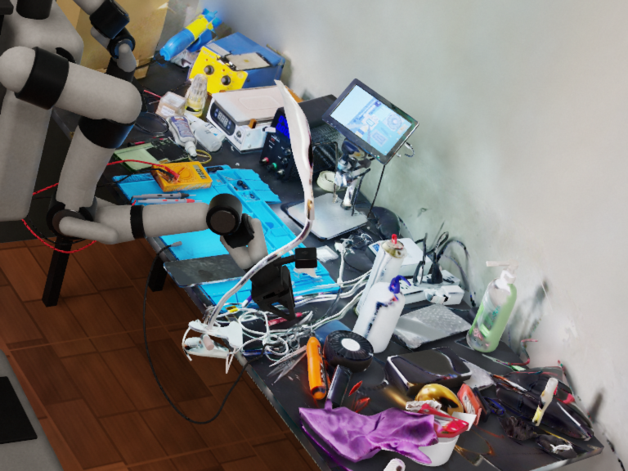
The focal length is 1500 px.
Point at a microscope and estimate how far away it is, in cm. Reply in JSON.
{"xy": [356, 121], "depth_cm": 312.0}
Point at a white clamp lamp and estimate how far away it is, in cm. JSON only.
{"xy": [305, 171], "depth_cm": 280.8}
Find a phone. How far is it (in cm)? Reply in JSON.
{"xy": [226, 266], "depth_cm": 297.9}
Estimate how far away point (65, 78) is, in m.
2.56
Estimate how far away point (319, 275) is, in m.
3.04
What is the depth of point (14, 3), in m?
2.68
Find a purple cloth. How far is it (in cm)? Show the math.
Location: (395, 425)
Endpoints: (315, 433), (436, 436)
Size in pixels = √((436 − 315)² + (436 − 433)²) = 121 px
Actual size ≈ 21.2 cm
Distance from the camera = focal length × actual size ÷ size in pixels = 1500 × 21.2 ÷ 121 = 262.8 cm
